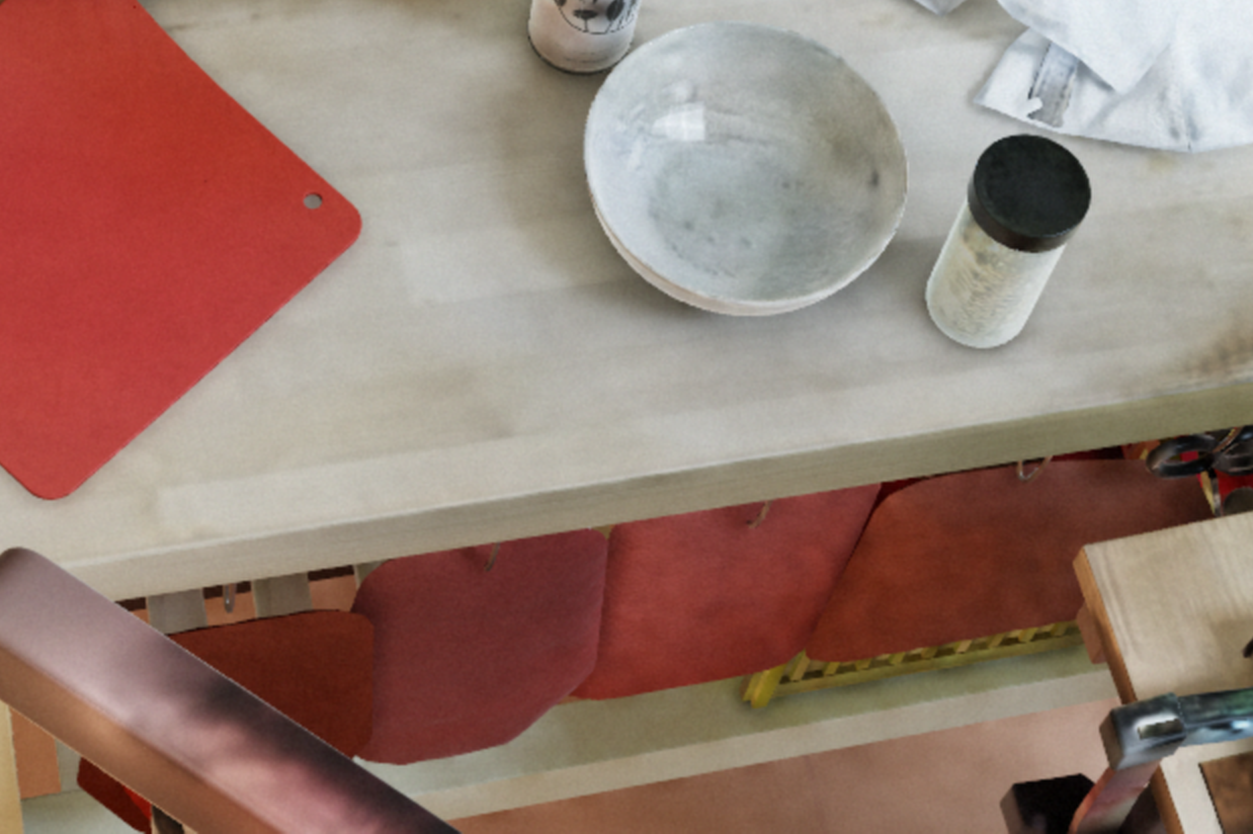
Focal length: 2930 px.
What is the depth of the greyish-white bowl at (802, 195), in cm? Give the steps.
Real size ≈ 14.0 cm
Edge pixels: (629, 52), (854, 277)
Apparent size = sqrt((854 - 629)^2 + (277 - 52)^2) = 318 px
Distance = focal length * real size / apparent size = 2930 * 14.0 / 318 = 129.0 cm
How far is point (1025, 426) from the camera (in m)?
1.288
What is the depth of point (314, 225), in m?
1.274
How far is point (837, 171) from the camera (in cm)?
131.1
